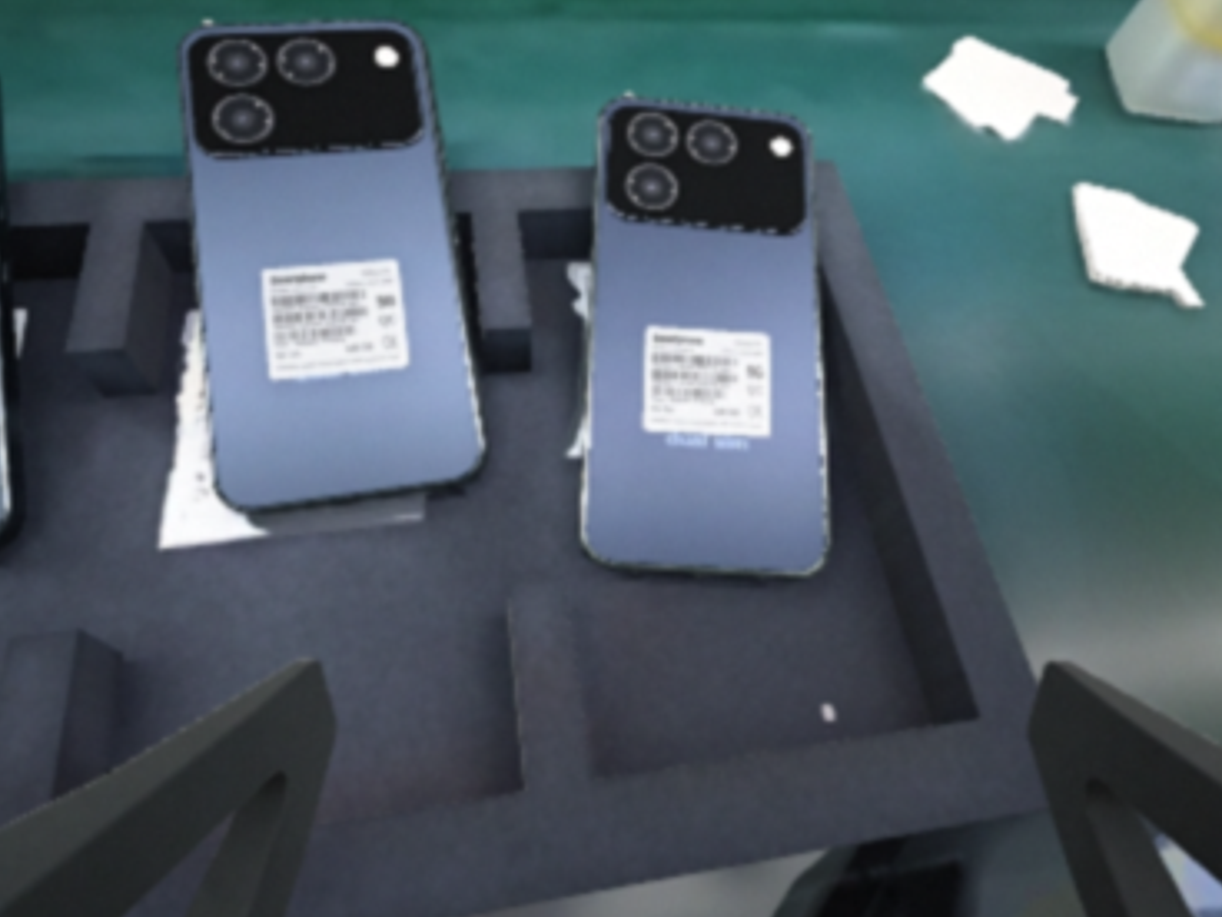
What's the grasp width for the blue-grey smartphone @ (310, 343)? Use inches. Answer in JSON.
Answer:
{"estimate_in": 3.1}
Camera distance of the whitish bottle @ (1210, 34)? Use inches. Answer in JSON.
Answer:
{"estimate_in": 13.6}
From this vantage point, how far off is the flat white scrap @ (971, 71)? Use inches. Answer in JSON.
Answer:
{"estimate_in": 14.9}
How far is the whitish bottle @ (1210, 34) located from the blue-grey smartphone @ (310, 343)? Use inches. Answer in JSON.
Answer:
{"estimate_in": 15.6}
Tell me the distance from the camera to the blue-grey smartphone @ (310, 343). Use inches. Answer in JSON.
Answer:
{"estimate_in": 9.2}
